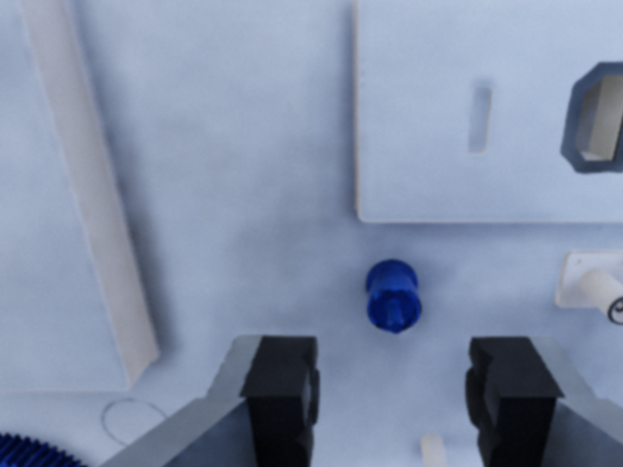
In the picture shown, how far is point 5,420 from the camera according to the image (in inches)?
5.89

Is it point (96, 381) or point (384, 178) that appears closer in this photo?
point (384, 178)

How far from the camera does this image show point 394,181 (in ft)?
0.29

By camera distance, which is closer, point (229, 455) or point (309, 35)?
point (229, 455)

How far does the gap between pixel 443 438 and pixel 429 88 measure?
115 mm

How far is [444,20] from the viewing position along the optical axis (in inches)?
2.98

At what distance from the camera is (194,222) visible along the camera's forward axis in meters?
0.11

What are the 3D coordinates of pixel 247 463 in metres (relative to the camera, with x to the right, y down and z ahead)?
(-0.009, 0.036, 0.063)

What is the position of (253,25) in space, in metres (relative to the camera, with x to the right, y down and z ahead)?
(-0.011, -0.047, 0.090)

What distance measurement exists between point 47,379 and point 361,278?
0.09m

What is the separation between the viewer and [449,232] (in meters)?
0.10

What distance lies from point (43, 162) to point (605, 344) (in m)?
0.16

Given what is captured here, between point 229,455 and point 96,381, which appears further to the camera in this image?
point 96,381

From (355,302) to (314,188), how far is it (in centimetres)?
3.6

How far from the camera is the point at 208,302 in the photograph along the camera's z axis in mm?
120

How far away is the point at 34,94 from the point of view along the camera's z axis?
9.0 cm

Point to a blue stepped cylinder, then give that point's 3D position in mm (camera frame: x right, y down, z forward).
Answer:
(394, 314), at (21, 19, 91)

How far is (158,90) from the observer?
0.325ft
